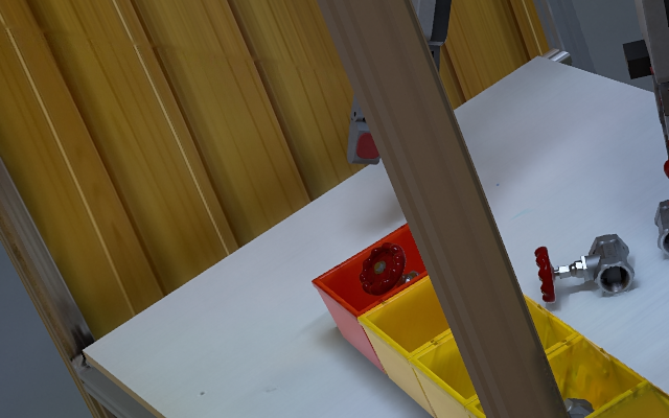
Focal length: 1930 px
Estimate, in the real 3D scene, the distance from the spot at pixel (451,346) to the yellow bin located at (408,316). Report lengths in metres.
Approximately 0.12 meters.
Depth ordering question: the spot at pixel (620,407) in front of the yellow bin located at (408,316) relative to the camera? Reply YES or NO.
YES.
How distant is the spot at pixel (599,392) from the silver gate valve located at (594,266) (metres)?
Approximately 0.21 meters.
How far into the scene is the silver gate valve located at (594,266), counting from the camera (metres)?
Approximately 2.08 meters.
